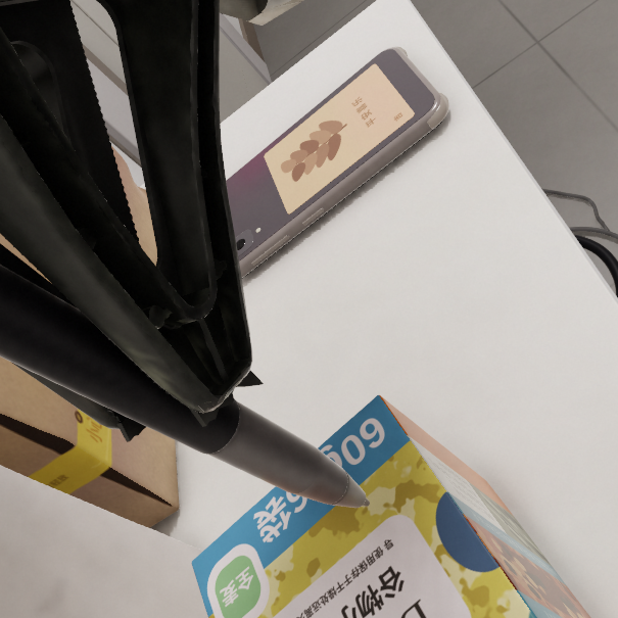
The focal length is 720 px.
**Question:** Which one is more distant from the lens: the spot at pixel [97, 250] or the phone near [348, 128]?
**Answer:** The phone near [348, 128]

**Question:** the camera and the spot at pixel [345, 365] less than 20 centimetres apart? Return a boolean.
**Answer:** False

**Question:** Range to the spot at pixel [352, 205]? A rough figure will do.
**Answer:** Roughly 37 centimetres

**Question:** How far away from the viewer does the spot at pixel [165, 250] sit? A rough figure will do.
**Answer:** Roughly 10 centimetres

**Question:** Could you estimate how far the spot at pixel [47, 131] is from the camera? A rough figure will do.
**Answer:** Roughly 8 centimetres

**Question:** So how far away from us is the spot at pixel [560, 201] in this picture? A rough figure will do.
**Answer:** Roughly 119 centimetres

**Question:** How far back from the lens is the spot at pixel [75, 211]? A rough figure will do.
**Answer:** Roughly 9 centimetres

